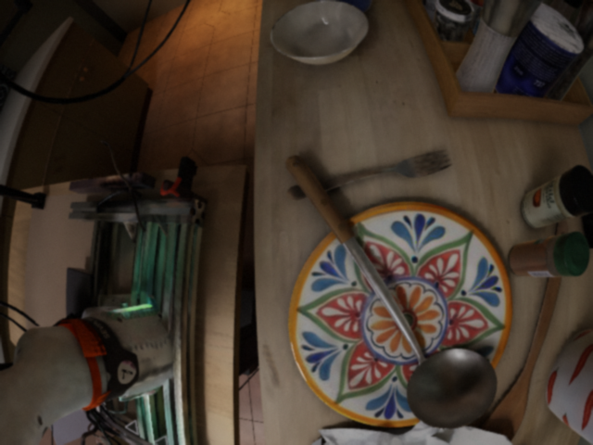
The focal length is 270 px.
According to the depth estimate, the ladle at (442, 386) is 9.2 inches from the camera.
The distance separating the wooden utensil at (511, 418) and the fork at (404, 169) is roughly 14.7 inches.
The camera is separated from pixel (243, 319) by 42.4 inches.
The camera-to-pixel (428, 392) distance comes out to 9.1 inches.
